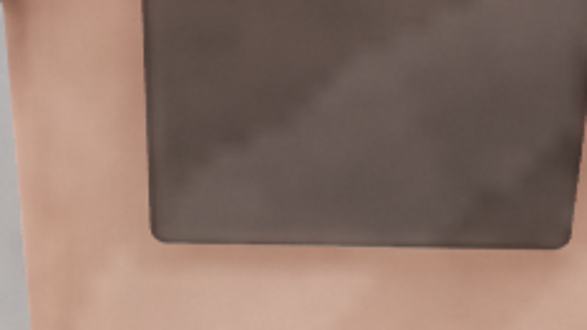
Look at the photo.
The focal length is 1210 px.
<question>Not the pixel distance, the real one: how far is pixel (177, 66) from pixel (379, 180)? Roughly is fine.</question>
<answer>about 1 inch</answer>
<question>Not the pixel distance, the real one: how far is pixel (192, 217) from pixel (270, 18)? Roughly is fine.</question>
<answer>about 1 inch</answer>
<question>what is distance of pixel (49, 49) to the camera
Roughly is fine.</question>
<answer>about 5 inches</answer>
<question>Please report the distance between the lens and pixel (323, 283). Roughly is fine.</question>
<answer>about 5 inches</answer>
